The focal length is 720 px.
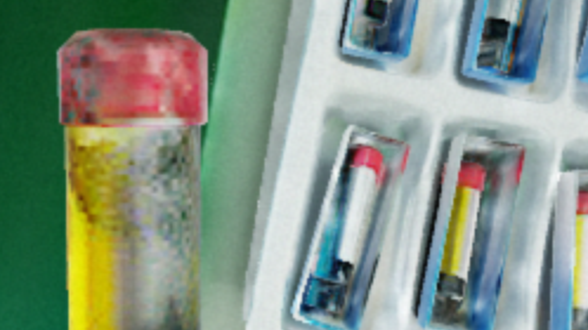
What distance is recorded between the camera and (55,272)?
34.9 centimetres

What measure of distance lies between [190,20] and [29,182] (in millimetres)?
118

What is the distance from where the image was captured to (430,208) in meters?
0.313

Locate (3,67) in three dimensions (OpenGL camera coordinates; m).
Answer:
(-0.150, 0.051, -0.358)

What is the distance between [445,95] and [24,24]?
215 millimetres

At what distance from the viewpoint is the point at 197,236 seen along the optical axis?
0.080m

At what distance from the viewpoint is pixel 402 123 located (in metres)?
0.312

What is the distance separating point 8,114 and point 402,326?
21.9cm

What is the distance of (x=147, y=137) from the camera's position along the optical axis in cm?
7.4

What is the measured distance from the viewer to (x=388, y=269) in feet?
0.992

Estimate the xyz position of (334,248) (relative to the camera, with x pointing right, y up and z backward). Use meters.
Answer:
(0.015, -0.033, -0.286)

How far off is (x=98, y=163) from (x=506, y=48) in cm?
26.5

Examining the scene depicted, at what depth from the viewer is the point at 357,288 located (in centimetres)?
29.8

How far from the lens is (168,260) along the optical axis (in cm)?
7.6
